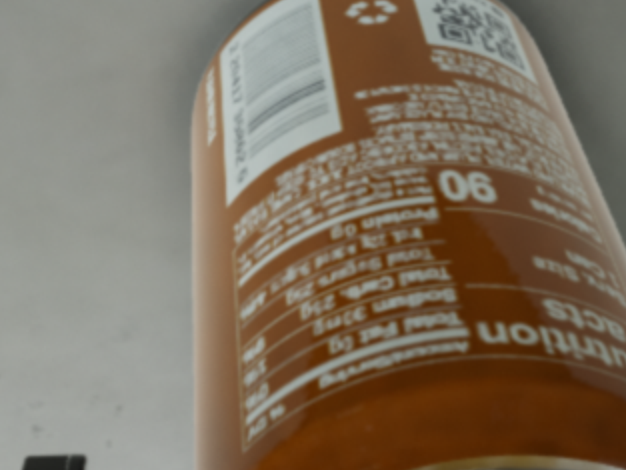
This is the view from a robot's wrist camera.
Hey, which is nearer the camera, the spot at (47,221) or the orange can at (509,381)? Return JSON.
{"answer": "orange can at (509,381)"}
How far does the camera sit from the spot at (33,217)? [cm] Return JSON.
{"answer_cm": 22.7}
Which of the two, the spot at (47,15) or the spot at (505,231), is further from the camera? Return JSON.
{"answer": "spot at (47,15)"}
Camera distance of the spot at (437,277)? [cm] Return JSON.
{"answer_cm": 13.9}
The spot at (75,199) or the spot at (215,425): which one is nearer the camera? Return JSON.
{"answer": "spot at (215,425)"}
